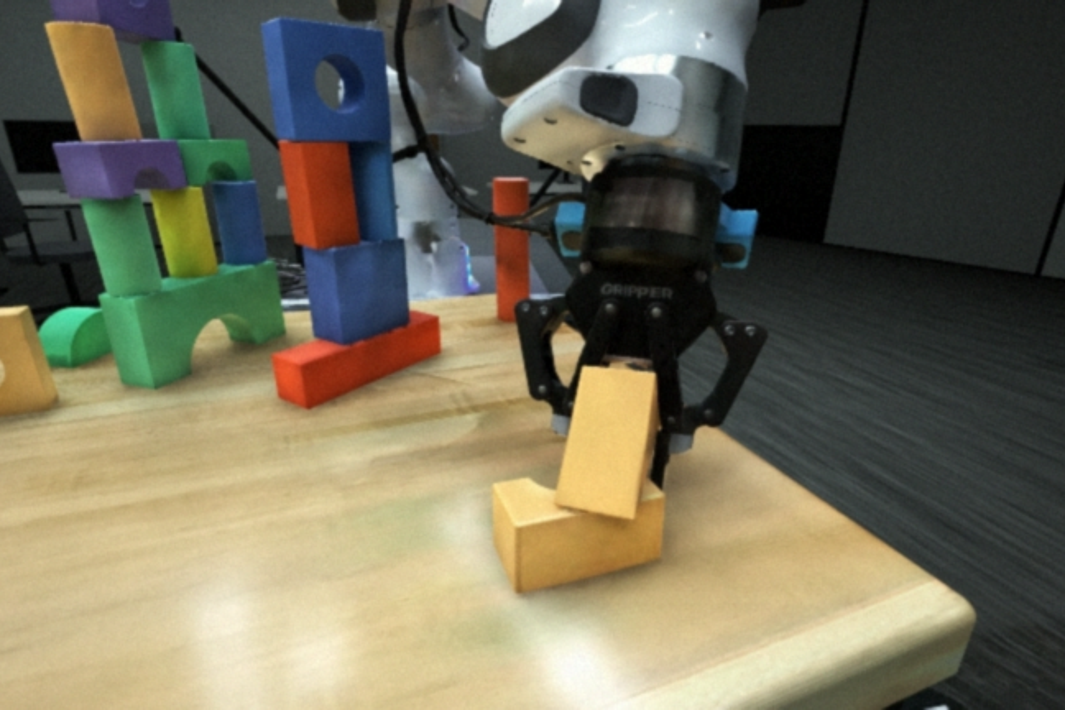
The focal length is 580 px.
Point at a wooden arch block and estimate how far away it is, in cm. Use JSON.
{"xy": [562, 548], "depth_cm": 26.8}
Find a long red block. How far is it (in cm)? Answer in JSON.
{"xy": [378, 359], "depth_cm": 49.0}
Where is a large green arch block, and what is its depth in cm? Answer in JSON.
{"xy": [140, 344], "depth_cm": 45.7}
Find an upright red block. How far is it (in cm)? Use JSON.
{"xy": [309, 211], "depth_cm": 42.8}
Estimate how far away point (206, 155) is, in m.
0.501
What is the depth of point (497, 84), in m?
0.374
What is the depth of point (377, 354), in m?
0.487
